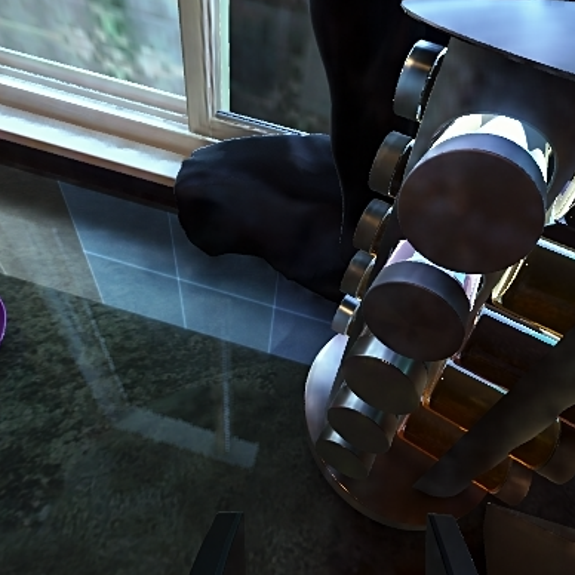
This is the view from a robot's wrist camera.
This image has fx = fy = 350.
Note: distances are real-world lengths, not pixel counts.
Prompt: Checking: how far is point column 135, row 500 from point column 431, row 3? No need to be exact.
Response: 37 centimeters.

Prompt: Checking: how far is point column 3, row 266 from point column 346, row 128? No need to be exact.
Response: 42 centimeters.

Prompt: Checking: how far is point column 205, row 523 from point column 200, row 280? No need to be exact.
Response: 25 centimeters.

